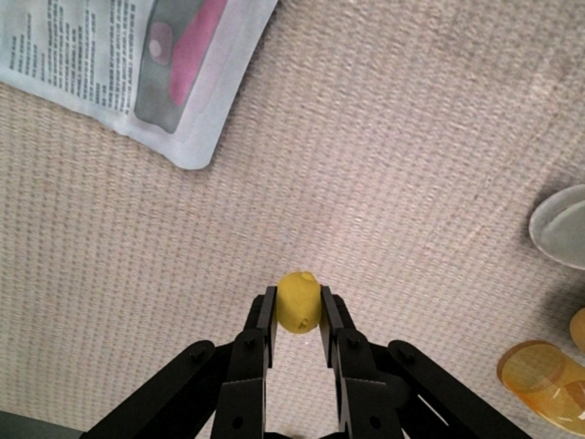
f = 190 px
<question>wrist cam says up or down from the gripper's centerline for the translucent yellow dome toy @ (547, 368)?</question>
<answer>Go down to aim at the translucent yellow dome toy @ (547, 368).</answer>
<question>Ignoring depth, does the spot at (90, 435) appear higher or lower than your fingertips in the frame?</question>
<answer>The spot at (90, 435) is lower in the frame.</answer>
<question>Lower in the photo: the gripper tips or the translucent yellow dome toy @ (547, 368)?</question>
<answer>The translucent yellow dome toy @ (547, 368) is lower in the photo.</answer>
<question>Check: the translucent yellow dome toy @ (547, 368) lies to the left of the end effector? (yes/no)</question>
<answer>no</answer>
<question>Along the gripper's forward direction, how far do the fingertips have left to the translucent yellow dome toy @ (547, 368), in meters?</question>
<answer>Roughly 0.056 m ahead of the tips.</answer>
